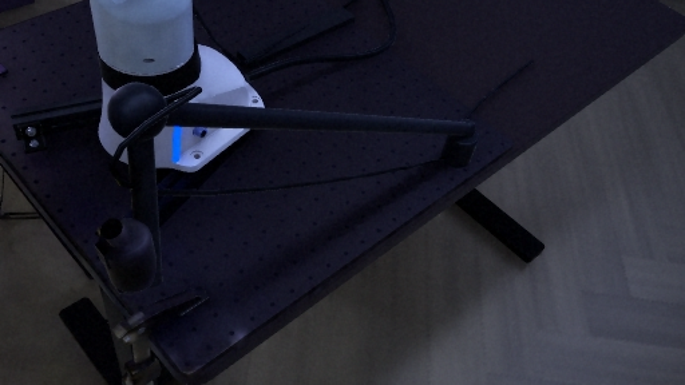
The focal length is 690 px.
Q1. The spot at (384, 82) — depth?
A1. The depth is 110.4 centimeters.

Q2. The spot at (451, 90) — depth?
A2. The depth is 113.1 centimeters.

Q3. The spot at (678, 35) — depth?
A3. The depth is 134.0 centimeters.

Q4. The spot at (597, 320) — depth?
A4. The depth is 180.7 centimeters.

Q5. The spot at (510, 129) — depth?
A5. The depth is 108.7 centimeters.

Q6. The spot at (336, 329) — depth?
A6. The depth is 168.0 centimeters.

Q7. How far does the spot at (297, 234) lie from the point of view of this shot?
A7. The spot at (297, 234) sits about 88.3 centimeters away.

